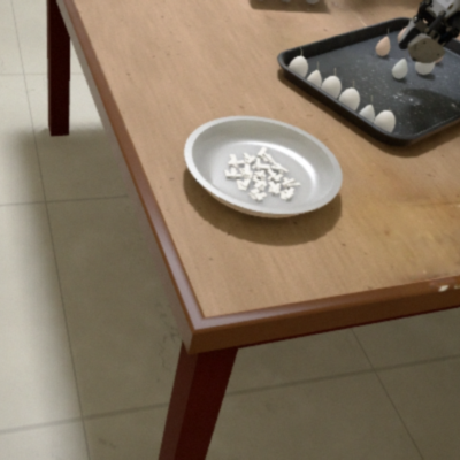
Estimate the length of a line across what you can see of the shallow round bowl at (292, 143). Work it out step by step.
True size ≈ 20.7 cm
Edge pixels: (185, 147), (340, 186)
Size in pixels = √((340 - 185)² + (186 - 147)²) = 160 px
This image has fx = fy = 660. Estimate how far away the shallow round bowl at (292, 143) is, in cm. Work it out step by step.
Depth = focal length × true size / size in pixels = 660 × 20.7 / 160 = 85.4 cm
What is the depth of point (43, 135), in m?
1.791
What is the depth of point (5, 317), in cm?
132.3
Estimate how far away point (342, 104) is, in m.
1.019
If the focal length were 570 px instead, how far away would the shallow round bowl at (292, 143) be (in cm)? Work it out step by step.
Depth = focal length × true size / size in pixels = 570 × 20.7 / 160 = 73.7 cm
